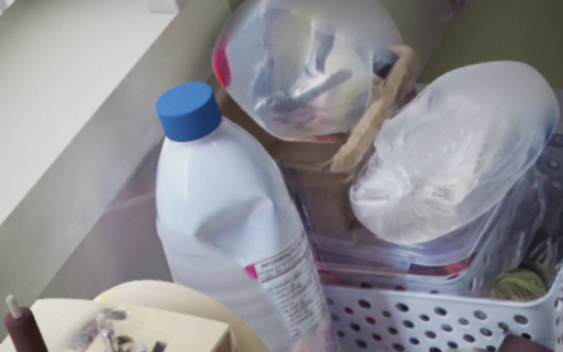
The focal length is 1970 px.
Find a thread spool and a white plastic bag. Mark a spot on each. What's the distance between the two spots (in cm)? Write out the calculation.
Thread spool: at (24, 330), depth ~ 86.2 cm
White plastic bag: at (473, 152), depth ~ 118.2 cm
Offset in the image plane ~ 24.2 cm
Depth offset = 118.2 - 86.2 = 32.0 cm
Straight-line distance = sqrt(offset in the image plane**2 + depth offset**2) = sqrt(24.2**2 + 32.0**2) = 40.1 cm
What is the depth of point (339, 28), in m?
1.294
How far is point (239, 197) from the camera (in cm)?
113.7
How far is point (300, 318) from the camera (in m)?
1.186
